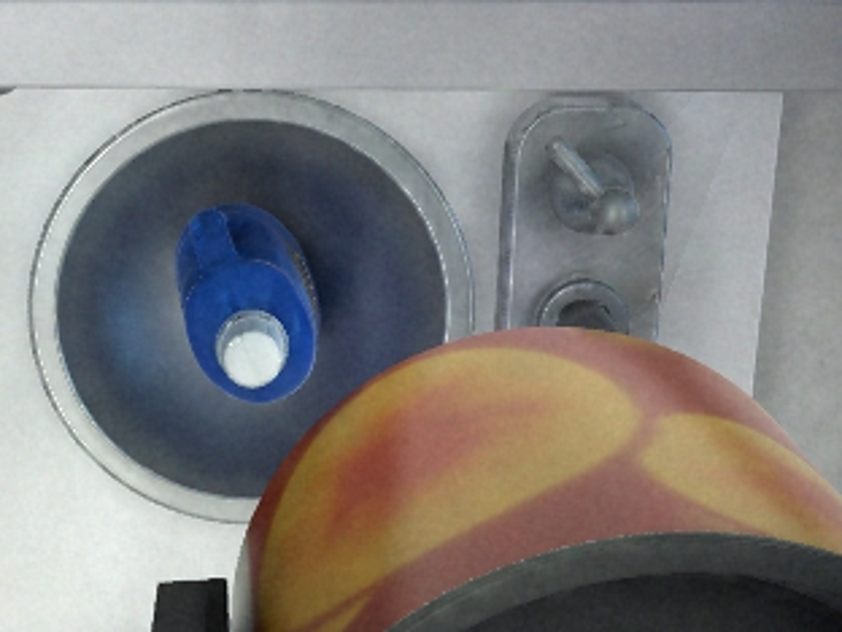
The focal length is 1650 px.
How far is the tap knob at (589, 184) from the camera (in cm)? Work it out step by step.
Actual span ~ 2.8 cm
Endpoints: (550, 187), (631, 182)
Apparent span = sqrt((631 - 550)**2 + (187 - 182)**2) = 81 px
Depth = focal length * actual span / apparent span = 1650 * 2.8 / 81 = 57.0 cm
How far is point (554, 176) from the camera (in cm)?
57.7
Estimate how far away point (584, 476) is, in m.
0.129
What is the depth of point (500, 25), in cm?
21.4
